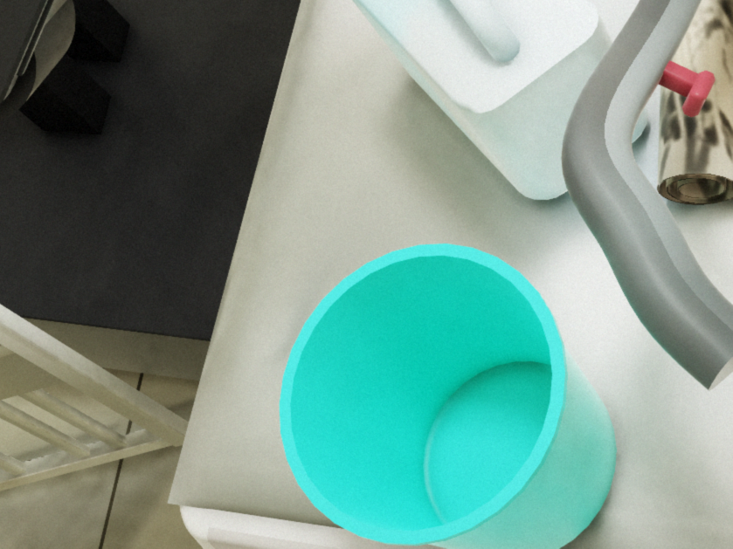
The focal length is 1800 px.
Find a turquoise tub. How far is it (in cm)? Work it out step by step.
Pixel: (453, 374)
Edge pixels: (280, 396), (599, 396)
Size in the image = 599 - 280 = 319 px
True size ≈ 17.8 cm
Depth = focal length * true size / size in the image = 1800 * 17.8 / 319 = 100.4 cm
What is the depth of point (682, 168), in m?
1.040
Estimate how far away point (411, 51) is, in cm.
102.9
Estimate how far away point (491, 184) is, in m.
1.155
